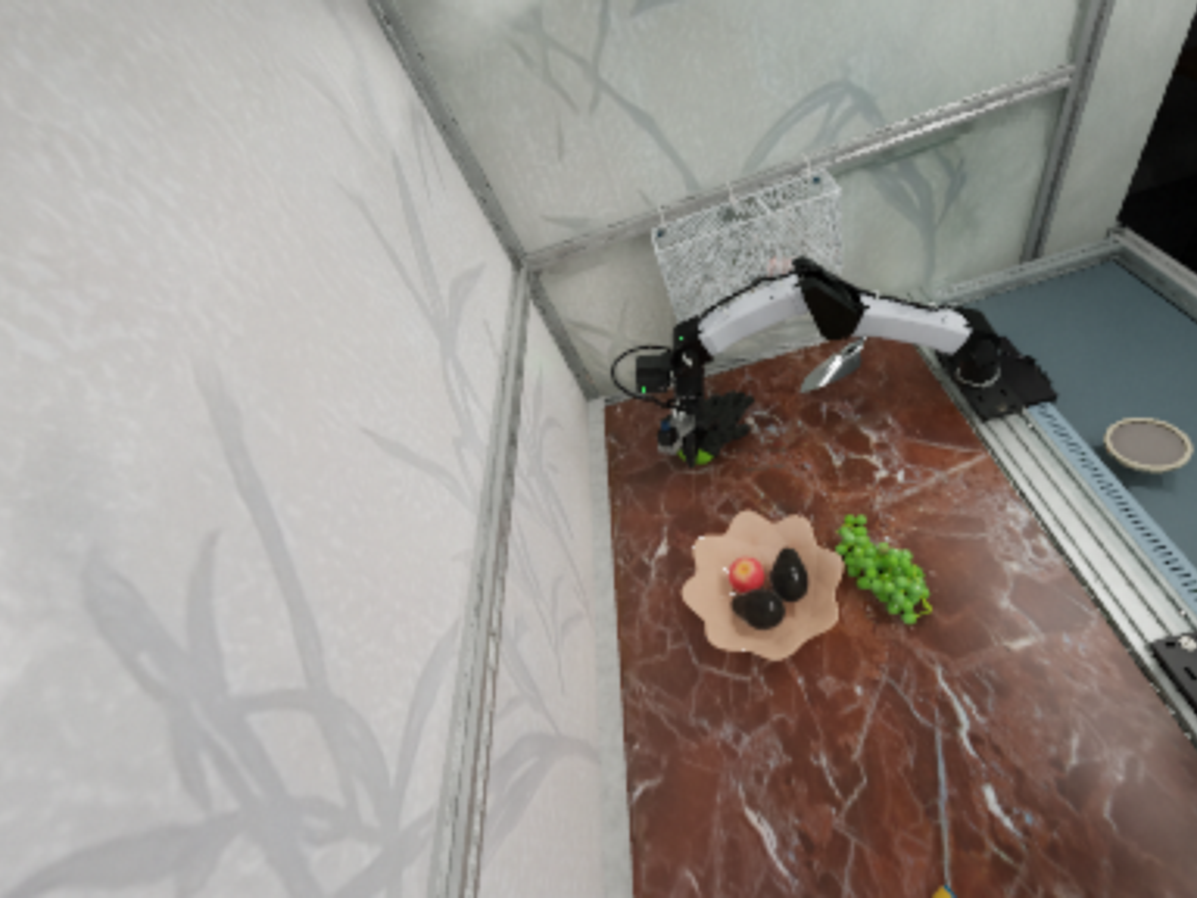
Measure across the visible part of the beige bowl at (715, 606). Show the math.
Physical size ≈ 22.4 cm
Opposite edges: (692, 577), (834, 593)
Apparent size = √((834 - 692)² + (593 - 577)²) = 143 px
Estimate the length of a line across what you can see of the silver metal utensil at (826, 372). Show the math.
Physical size ≈ 14.1 cm
Opposite edges: (801, 387), (859, 353)
Apparent size = √((859 - 801)² + (387 - 353)²) = 67 px
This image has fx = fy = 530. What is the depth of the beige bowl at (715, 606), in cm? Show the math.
Depth = focal length × physical size / apparent size = 530 × 22.4 / 143 = 83.0 cm
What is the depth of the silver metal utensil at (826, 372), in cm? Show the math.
Depth = focal length × physical size / apparent size = 530 × 14.1 / 67 = 111.5 cm
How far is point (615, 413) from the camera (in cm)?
127.2
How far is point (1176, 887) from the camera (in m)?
0.559
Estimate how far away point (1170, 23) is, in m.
0.883
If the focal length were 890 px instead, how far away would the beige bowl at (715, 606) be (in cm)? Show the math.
Depth = focal length × physical size / apparent size = 890 × 22.4 / 143 = 139.4 cm
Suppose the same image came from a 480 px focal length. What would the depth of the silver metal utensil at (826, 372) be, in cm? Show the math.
Depth = focal length × physical size / apparent size = 480 × 14.1 / 67 = 101.0 cm
